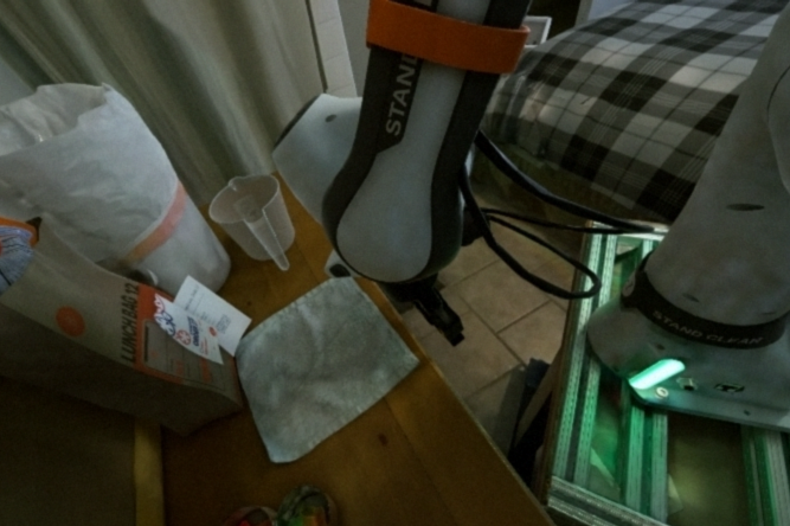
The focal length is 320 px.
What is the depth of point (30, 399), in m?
0.330
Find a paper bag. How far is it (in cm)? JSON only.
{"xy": [33, 342], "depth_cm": 26.6}
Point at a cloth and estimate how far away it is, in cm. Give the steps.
Location: (288, 378)
Edge pixels: (252, 411), (382, 315)
Size in pixels = √((382 − 252)² + (411 − 315)²) = 162 px
True size ≈ 23.2 cm
Depth = focal length × true size / size in pixels = 320 × 23.2 / 162 = 45.8 cm
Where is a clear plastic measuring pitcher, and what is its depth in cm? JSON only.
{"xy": [259, 224], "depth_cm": 54.0}
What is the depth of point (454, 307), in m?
1.485
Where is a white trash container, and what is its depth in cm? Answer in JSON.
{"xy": [65, 178], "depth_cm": 35.6}
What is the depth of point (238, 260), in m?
0.658
